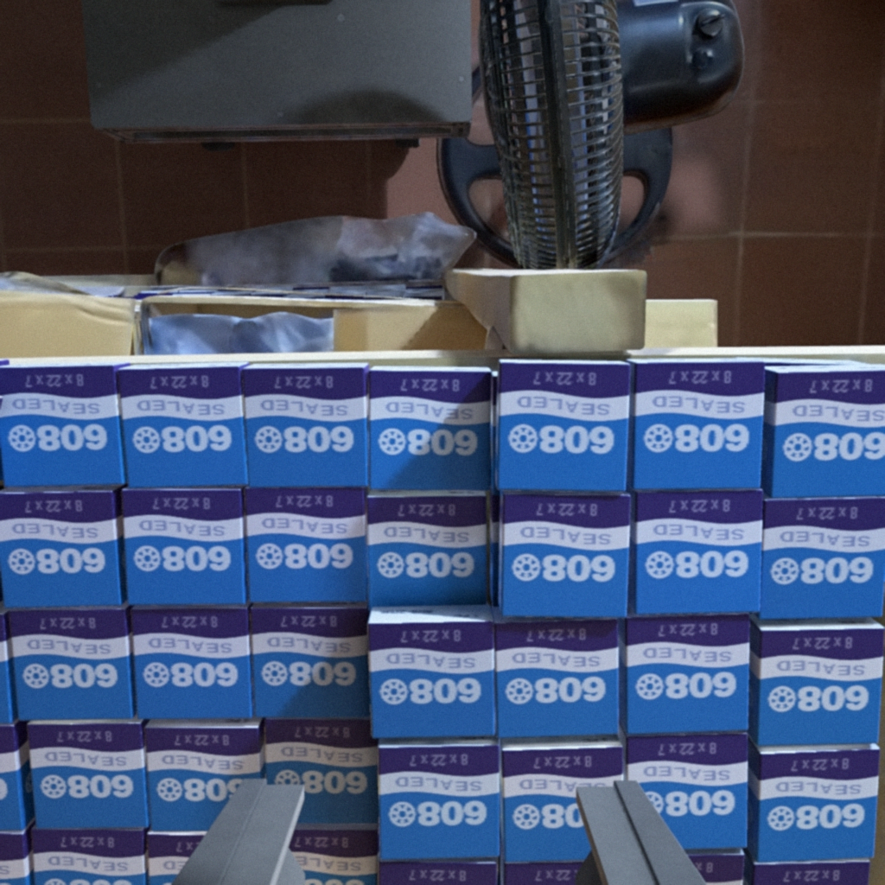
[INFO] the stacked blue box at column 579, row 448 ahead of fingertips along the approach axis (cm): 6.9
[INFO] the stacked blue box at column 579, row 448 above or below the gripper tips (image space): above
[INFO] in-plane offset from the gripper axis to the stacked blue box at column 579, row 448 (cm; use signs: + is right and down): +3.8, -7.1
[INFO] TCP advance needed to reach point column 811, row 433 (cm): 6.9
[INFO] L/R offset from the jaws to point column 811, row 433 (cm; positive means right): +10.1
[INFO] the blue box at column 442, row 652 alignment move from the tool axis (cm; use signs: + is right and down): +0.0, -1.2
